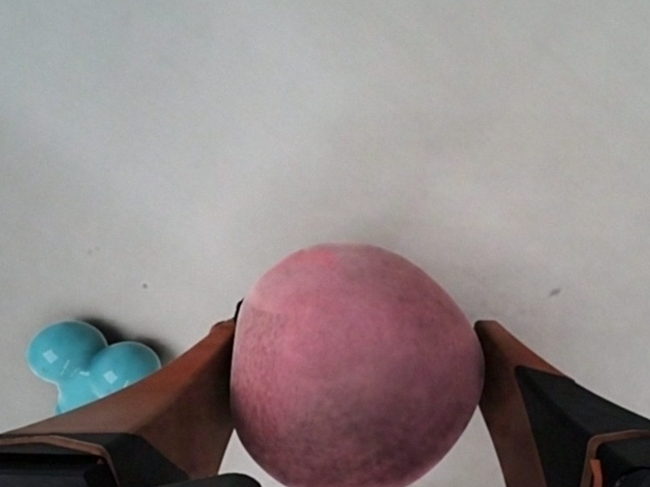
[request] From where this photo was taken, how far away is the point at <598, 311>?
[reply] I'd estimate 7.2 inches.
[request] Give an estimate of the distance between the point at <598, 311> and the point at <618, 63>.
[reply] Roughly 4.8 inches in a straight line.
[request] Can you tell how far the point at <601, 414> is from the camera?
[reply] The camera is 2.4 inches from the point at <601, 414>.
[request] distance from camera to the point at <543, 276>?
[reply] Its depth is about 7.1 inches.
